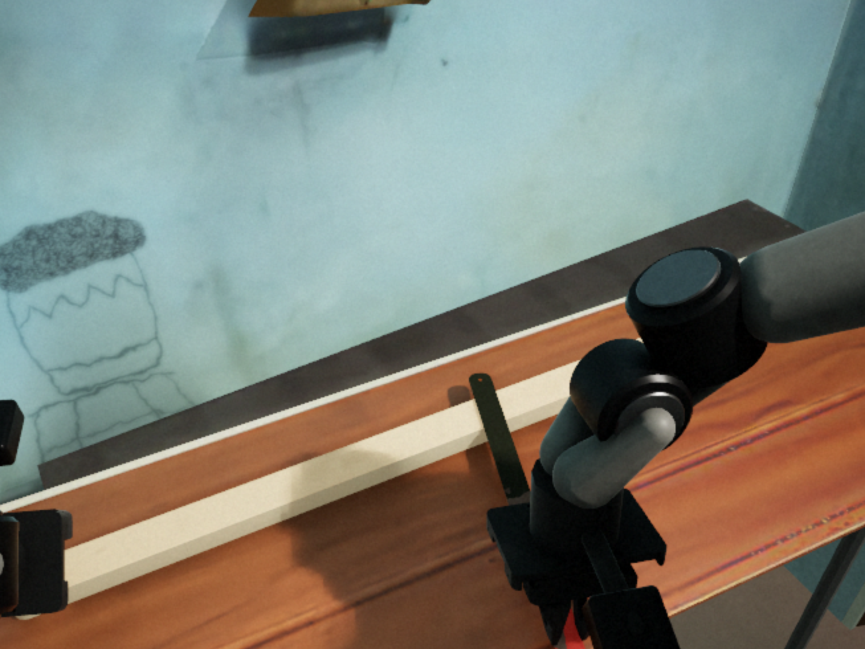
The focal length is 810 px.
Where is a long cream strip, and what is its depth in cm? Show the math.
Position in the image: (268, 499)
Opposite edges: (262, 478), (279, 521)
Size in pixels = √((279 - 262)² + (521 - 478)²) = 46 px
Actual size ≈ 3.9 cm
Depth = focal length · actual size / size in pixels = 810 · 3.9 / 46 = 68.7 cm
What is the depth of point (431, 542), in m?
0.66
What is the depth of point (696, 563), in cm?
64.6
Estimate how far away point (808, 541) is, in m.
0.66
